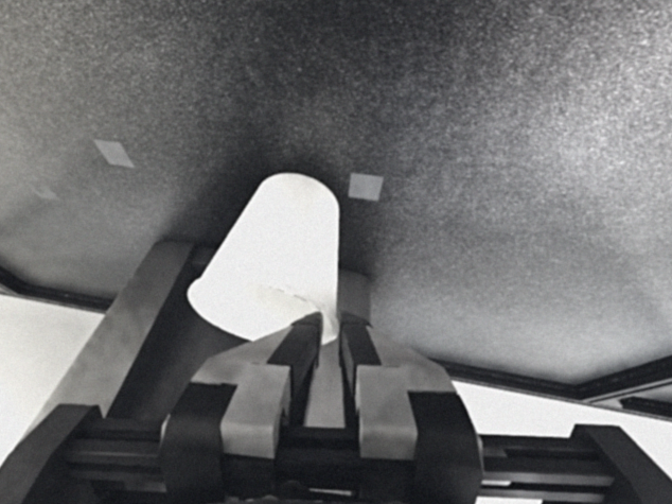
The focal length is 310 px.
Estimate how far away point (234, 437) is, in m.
0.070
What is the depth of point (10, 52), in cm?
16.5
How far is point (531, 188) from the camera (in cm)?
17.4
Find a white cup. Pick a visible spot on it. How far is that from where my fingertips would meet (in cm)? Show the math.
Where the fingertips would meet: pixel (331, 316), depth ≈ 16.5 cm
White cup: pixel (281, 274), depth ≈ 13.3 cm
Ahead = object depth − fingertip depth = 13.3 − 16.5 = -3.2 cm
Right of the fingertips ≈ -2.3 cm
Down from the fingertips ≈ -2.4 cm
Distance = √(ahead² + right² + down²) = √((-3.2)² + (-2.3)² + (-2.4)²) = 4.6 cm
